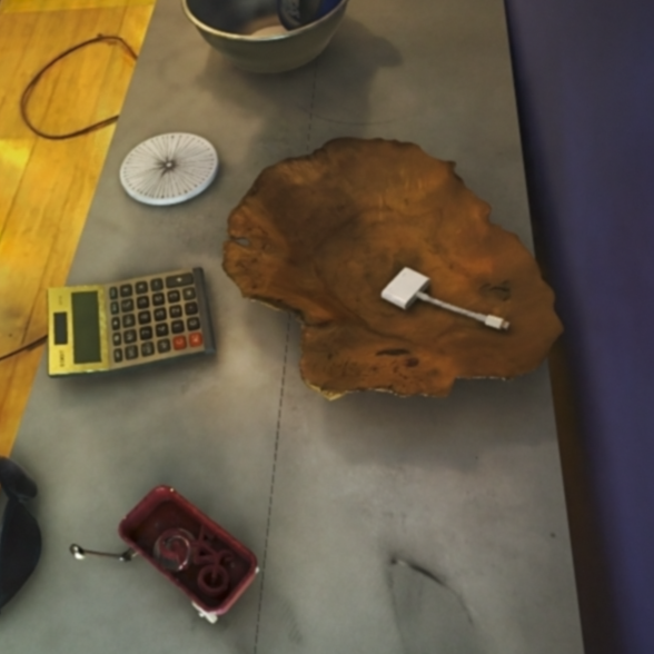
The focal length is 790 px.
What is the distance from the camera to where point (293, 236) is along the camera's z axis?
731 millimetres

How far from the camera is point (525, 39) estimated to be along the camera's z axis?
852mm

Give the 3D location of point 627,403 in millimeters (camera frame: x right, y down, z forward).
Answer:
(194, 49, 509)

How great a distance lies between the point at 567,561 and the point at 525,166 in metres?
0.470

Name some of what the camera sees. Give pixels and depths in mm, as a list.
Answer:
- desk calculator (114, 336): 692 mm
- black folded wraparound sunglasses (10, 553): 567 mm
- red bicycle key fob (188, 544): 545 mm
- red toy wagon (170, 505): 583 mm
- white round coaster (181, 177): 821 mm
- white video adapter (410, 285): 695 mm

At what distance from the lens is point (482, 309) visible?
0.669 m

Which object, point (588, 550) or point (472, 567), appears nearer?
point (472, 567)

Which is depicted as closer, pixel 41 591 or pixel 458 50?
pixel 41 591

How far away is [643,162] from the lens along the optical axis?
46.3cm

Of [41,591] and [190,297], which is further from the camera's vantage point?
[190,297]

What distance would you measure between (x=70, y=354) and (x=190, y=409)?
0.382 feet

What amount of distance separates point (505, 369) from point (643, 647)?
21.3 cm

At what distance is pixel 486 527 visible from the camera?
58.0cm

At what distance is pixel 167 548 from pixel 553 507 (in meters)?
0.284

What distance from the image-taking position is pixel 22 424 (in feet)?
2.187

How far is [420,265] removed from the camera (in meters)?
0.717

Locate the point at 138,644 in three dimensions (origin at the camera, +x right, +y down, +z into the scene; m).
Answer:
(-0.132, 0.223, 0.550)

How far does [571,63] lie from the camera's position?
64.1cm
